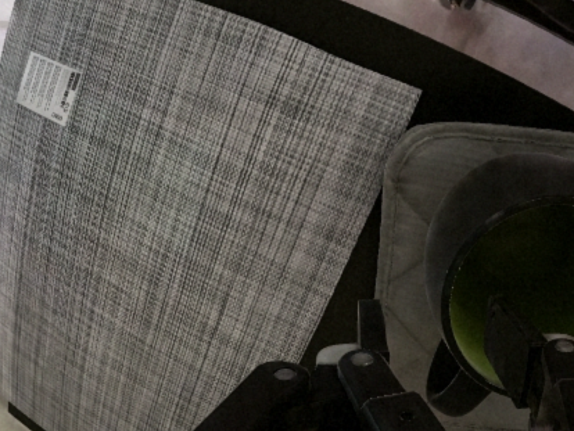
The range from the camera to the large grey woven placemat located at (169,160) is 33.7 centimetres.
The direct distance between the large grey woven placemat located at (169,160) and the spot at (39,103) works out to 13.1 centimetres.
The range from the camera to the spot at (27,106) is 36.7 centimetres.
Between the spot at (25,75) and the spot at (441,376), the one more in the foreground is the spot at (441,376).
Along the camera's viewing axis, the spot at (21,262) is 41.0 centimetres out.
